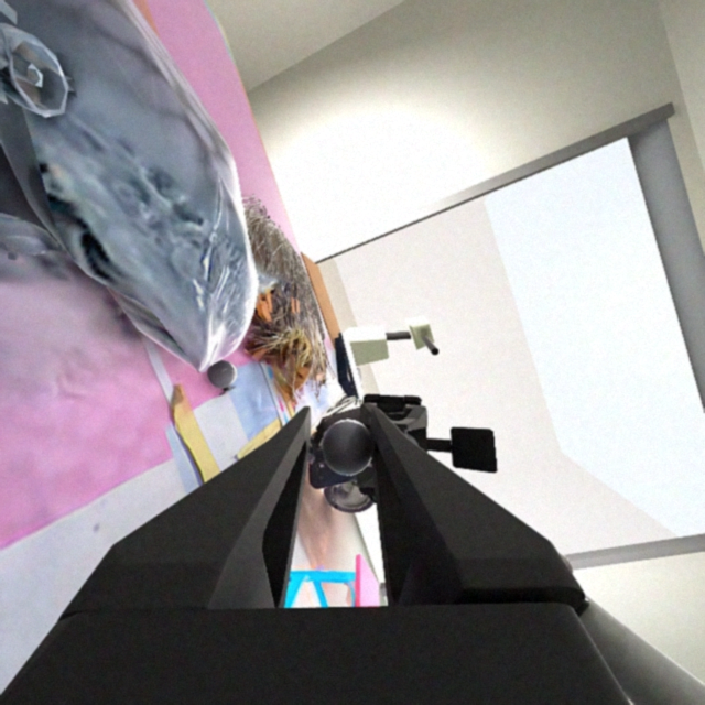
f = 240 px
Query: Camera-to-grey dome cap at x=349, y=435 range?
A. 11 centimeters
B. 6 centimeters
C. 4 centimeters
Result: A.
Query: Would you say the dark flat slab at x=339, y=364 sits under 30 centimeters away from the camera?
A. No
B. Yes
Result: A.
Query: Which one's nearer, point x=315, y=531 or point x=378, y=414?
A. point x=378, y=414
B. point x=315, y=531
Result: A.
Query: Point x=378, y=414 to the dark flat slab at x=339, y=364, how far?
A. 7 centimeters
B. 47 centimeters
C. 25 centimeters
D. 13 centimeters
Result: B.
